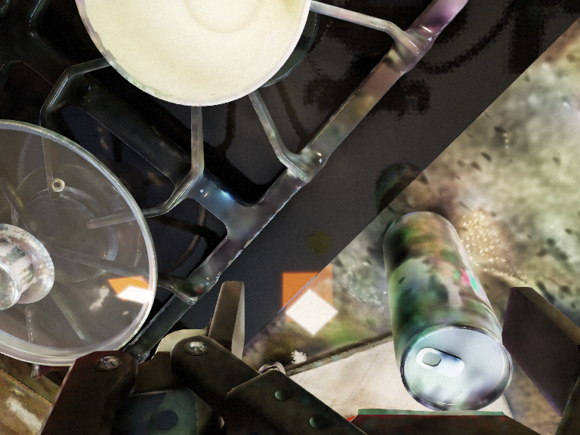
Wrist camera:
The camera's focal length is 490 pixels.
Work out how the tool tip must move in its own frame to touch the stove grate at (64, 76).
16.9 centimeters left, 7.0 centimeters up, 16.8 centimeters forward.
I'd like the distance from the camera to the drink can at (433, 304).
25.0 centimeters.
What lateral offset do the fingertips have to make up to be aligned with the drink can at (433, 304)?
4.7 centimeters right.
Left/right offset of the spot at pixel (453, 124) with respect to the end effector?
9.1 centimeters right.
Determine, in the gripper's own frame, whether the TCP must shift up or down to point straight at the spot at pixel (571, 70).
Up.
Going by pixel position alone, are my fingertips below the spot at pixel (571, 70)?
Yes.
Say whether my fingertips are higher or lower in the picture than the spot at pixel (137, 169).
Lower.
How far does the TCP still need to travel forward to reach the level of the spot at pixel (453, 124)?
19.0 centimeters.
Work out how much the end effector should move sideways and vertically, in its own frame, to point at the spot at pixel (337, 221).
1.3 centimeters right, 4.0 centimeters down.
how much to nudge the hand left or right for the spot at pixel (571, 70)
16.3 centimeters right.
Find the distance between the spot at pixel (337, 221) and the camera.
38.2 centimeters.
